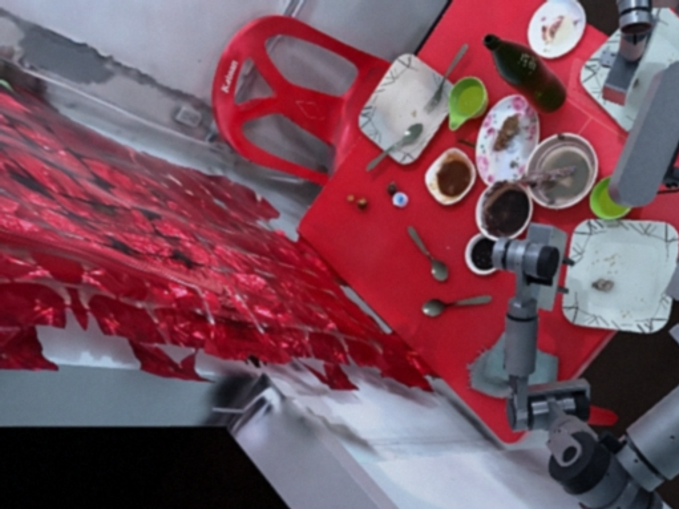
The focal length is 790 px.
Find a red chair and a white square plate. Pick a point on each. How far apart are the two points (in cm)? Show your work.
Red chair: pixel (330, 128), depth ≈ 227.7 cm
White square plate: pixel (646, 306), depth ≈ 147.7 cm
Difference in the image plane ≈ 86.8 cm
Depth difference = 227.7 − 147.7 = 80.0 cm
Distance = √(difference in the image plane² + depth difference²) = √(86.8² + 80.0²) = 118.0 cm
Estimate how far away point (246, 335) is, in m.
1.266
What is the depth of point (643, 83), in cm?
153.0
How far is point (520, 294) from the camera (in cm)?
122.1
